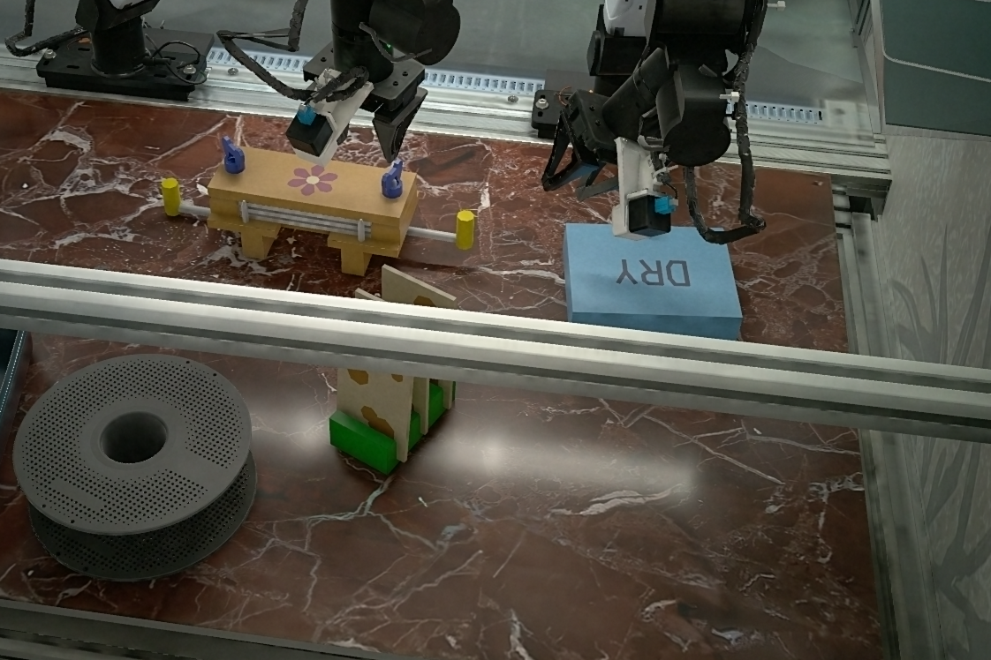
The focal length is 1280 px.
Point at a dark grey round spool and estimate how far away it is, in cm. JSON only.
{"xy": [104, 455], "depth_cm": 107.1}
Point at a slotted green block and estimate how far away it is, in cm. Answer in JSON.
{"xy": [348, 431], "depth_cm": 114.1}
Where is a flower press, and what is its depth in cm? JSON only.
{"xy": [352, 253], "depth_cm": 131.8}
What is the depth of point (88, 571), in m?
1.064
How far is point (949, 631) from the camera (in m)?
1.084
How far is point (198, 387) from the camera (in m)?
1.128
